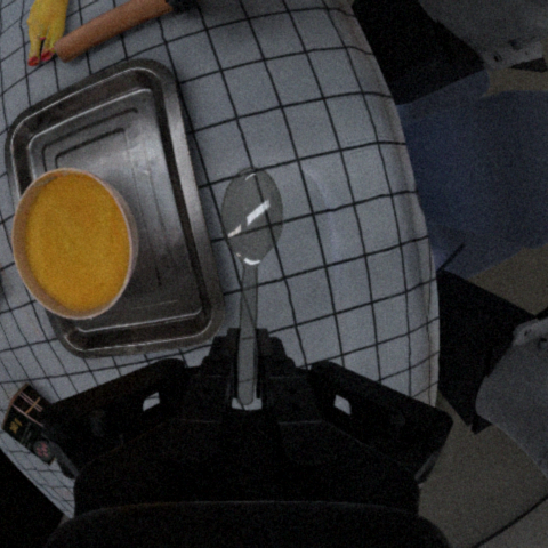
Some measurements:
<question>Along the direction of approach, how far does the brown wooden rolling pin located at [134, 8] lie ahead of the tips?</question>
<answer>6 centimeters in the pointing direction.</answer>
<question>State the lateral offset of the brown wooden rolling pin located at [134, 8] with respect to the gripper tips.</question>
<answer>Approximately 10 centimeters left.</answer>
